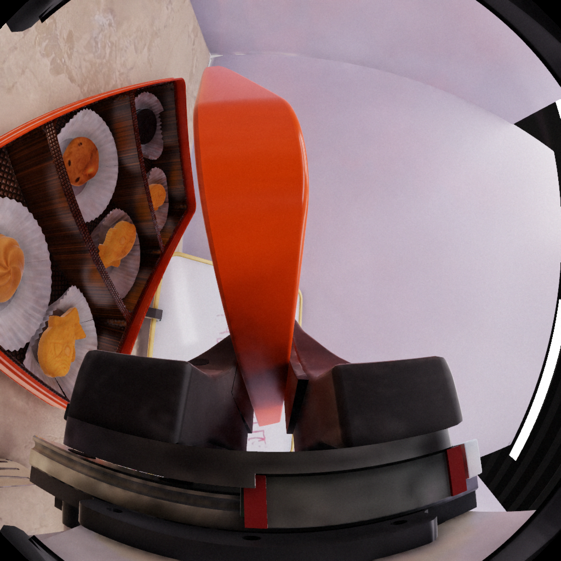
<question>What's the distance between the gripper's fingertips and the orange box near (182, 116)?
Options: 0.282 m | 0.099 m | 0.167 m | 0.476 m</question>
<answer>0.282 m</answer>
